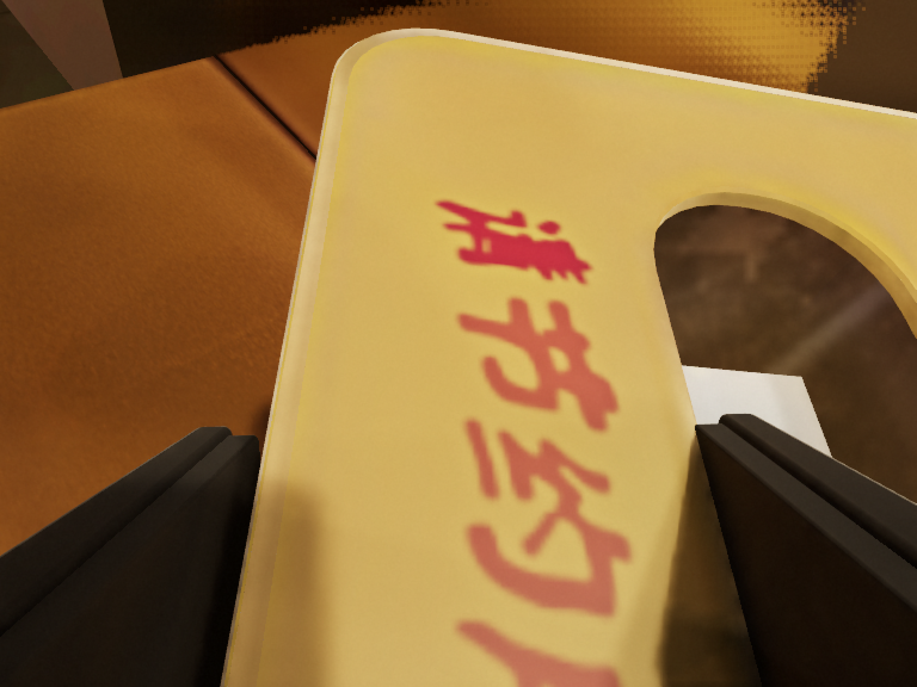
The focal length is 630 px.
To point right at point [736, 210], I need to shift 5.7 centimeters right and 3.7 centimeters up.
To point right at point [32, 127], I need to shift 25.1 centimeters left and 9.1 centimeters up.
The gripper's remaining advance to be level with point [32, 127] is 31.6 centimeters.
